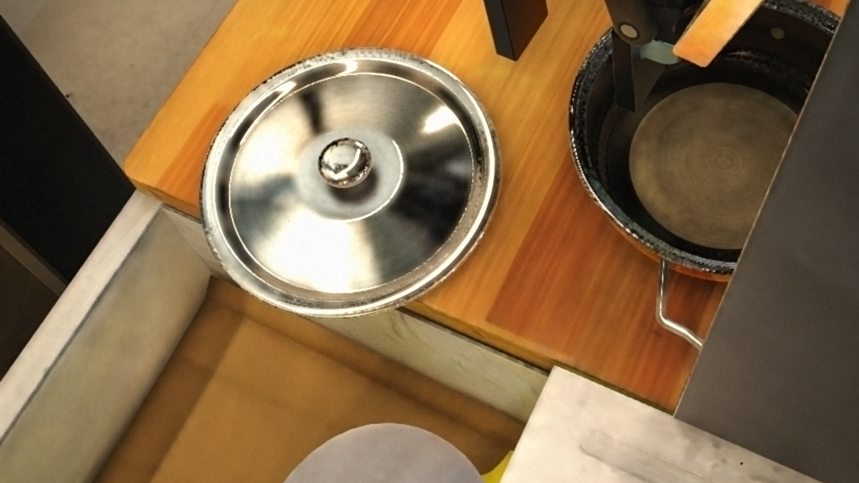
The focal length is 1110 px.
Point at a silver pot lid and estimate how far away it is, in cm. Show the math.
Location: (353, 231)
Endpoints: (204, 232), (496, 134)
Apparent span = sqrt((496 - 204)^2 + (232 - 134)^2) = 308 px
Actual span ≈ 9.9 cm
Depth = focal length * actual span / apparent span = 1110 * 9.9 / 308 = 35.7 cm
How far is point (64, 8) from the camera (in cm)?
114.4
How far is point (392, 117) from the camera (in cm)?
37.2
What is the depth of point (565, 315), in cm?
33.6
